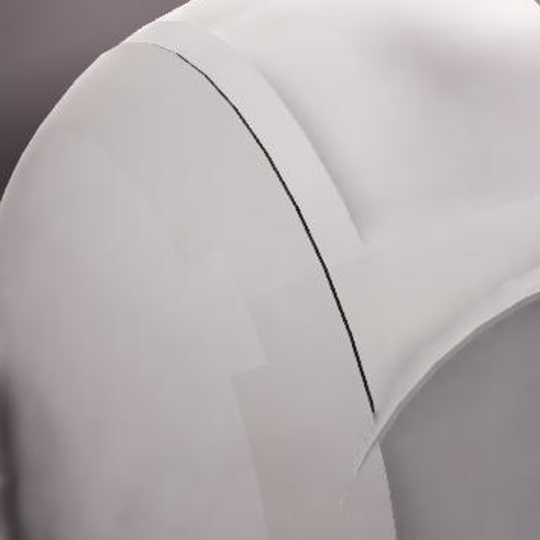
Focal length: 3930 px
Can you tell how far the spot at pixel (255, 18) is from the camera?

about 50.2 cm

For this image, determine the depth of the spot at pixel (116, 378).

about 47.5 cm

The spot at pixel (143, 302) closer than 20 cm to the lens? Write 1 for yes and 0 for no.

0

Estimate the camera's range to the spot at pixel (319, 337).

about 46.5 cm

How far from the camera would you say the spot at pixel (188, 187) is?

about 47.4 cm

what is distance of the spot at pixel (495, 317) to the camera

about 46.5 cm

